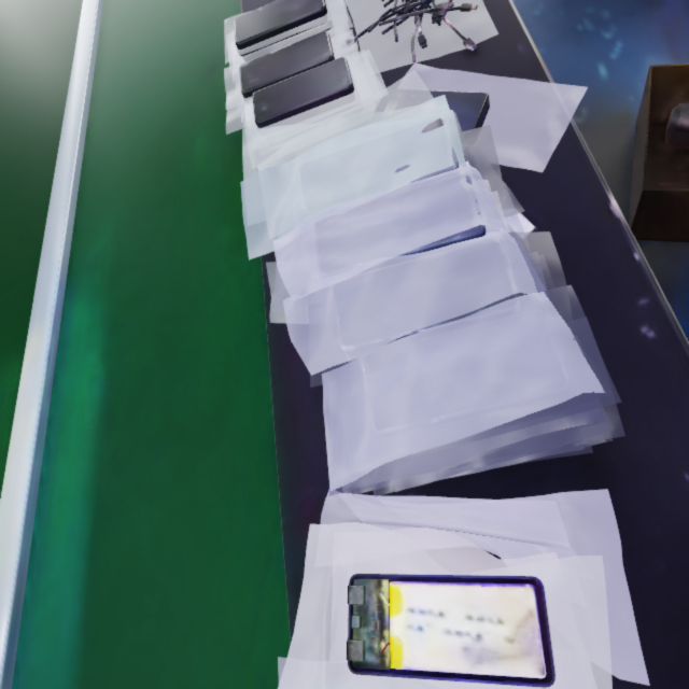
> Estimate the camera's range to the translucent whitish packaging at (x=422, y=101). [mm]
481 millimeters
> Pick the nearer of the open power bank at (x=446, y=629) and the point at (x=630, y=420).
the open power bank at (x=446, y=629)
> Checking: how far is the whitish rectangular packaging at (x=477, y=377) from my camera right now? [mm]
359 millimeters
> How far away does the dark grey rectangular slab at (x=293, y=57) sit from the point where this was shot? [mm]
723 millimeters
